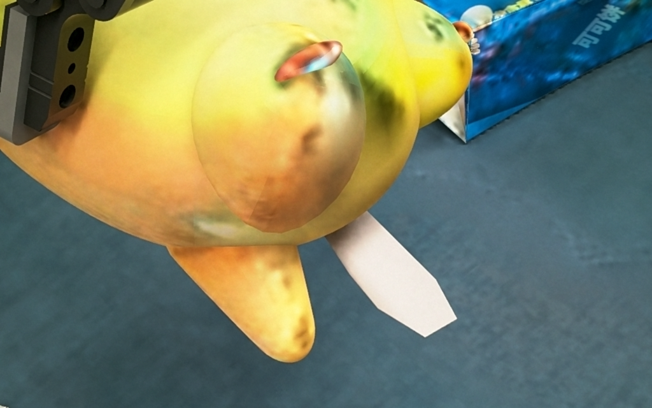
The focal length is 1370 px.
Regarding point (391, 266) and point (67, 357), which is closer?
point (391, 266)

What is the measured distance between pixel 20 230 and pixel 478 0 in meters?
0.20

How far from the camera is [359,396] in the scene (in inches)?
19.29

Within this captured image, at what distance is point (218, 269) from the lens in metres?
0.38

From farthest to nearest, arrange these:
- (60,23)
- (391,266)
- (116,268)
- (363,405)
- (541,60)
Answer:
(541,60)
(116,268)
(363,405)
(391,266)
(60,23)

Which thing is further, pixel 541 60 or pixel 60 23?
pixel 541 60

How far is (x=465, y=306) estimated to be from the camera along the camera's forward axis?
51.6 cm

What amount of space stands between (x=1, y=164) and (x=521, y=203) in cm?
21.0

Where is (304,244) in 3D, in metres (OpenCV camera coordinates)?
(-0.009, 0.016, 0.534)

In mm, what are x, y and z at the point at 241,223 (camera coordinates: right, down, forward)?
(-22, 5, 366)

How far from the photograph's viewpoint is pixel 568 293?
522 millimetres

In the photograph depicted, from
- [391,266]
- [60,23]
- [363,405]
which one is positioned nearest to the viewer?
[60,23]

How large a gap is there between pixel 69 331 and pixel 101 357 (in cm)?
1.7

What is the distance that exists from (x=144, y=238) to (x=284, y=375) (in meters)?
0.13

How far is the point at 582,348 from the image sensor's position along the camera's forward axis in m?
0.51

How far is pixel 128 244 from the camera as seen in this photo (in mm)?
531

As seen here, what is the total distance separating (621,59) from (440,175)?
0.357 ft

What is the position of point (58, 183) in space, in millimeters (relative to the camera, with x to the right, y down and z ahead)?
(-74, -6, 377)

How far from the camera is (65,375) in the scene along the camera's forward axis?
1.615ft

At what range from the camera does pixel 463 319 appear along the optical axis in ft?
1.68

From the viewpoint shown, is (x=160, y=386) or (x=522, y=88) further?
(x=522, y=88)

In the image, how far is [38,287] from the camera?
0.52m

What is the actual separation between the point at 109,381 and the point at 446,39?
18.5 centimetres
